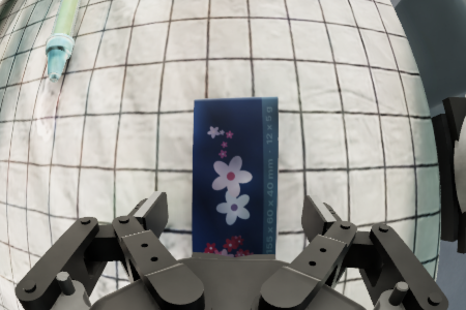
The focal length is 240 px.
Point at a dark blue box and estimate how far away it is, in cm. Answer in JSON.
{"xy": [246, 172], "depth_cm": 13.9}
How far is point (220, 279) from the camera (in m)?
0.07
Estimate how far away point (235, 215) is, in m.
0.14
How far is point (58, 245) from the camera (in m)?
0.07
